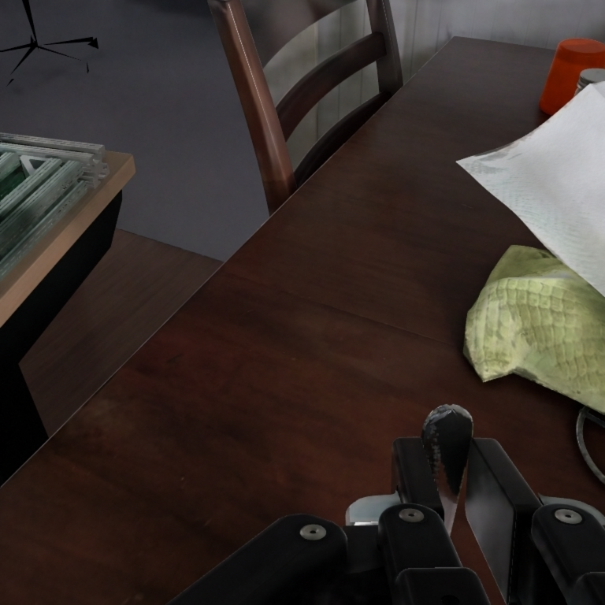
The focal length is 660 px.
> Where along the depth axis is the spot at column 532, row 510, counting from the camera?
0.127 metres
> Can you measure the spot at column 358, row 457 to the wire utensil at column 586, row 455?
0.159 metres
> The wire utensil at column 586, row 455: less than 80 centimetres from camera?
yes
